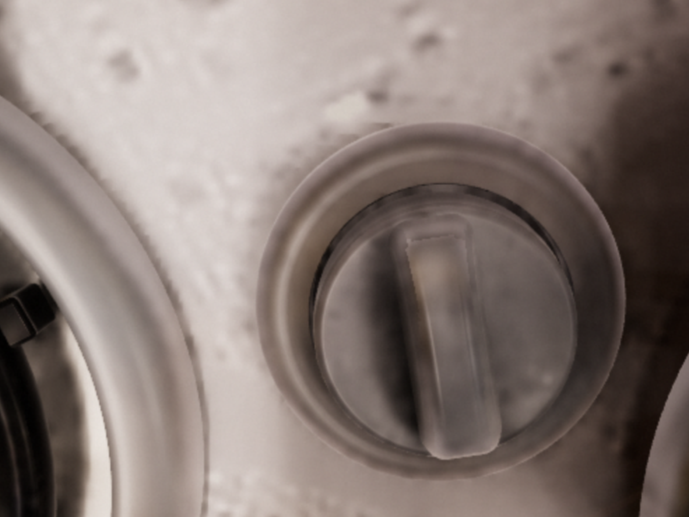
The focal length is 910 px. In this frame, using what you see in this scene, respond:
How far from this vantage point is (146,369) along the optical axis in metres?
0.129

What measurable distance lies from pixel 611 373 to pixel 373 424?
38 mm

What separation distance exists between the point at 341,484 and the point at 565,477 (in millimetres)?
34

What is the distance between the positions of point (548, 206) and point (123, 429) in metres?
0.067

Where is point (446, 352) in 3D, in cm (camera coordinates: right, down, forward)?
(1.3, 1.2, 11.5)

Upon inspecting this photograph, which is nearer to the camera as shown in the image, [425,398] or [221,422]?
[425,398]

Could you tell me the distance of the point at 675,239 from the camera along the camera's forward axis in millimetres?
133

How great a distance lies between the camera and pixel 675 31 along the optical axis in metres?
0.127

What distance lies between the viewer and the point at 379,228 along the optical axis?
12.2cm

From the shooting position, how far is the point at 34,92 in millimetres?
131

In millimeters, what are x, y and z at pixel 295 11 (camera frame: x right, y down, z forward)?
(-7, -35, 128)

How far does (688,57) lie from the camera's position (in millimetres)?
128

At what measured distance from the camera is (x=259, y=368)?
5.48 inches

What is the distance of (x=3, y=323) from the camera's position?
12.1 cm

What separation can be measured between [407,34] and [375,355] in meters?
0.045
